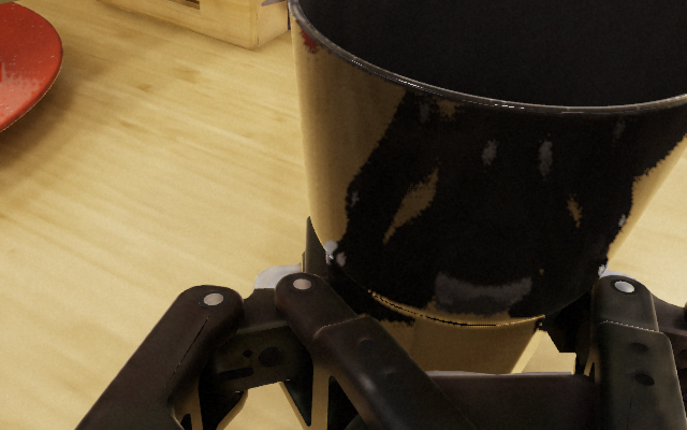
range to point (81, 159) (centimeters) = 28
point (288, 334) depth from viewpoint (centimeters) = 12
closest between point (75, 175) and point (496, 304) = point (496, 304)
distance from camera to point (441, 426) (centimeters) = 8
camera range to point (215, 36) (centimeters) = 40
distance camera to point (79, 48) (centimeters) = 38
